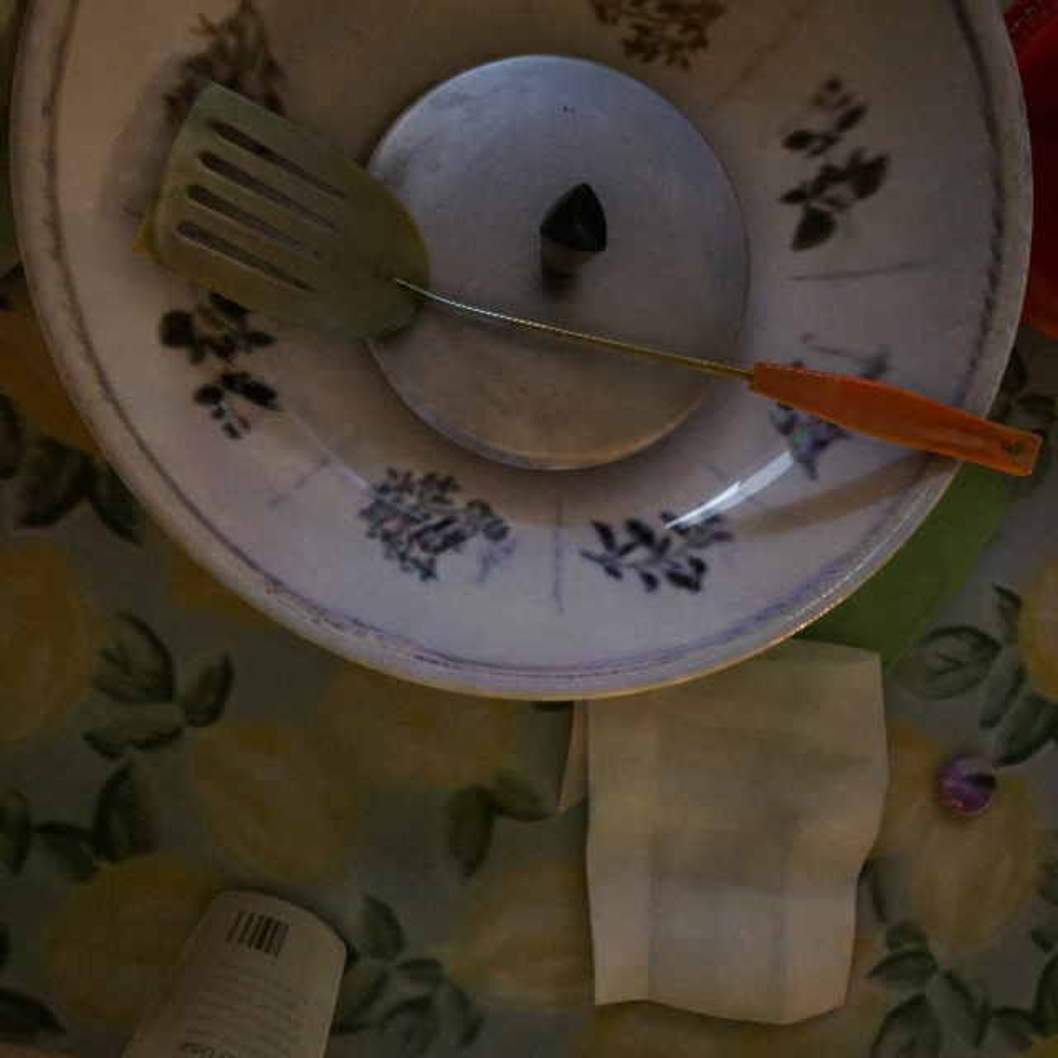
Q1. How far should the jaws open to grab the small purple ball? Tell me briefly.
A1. The small purple ball measures 27 millimetres across.

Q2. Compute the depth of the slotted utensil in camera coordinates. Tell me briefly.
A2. Seen from the camera, the slotted utensil lies at a depth of 225 millimetres.

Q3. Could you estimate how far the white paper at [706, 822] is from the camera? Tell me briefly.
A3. Seen from the camera, the white paper at [706, 822] lies at a depth of 283 millimetres.

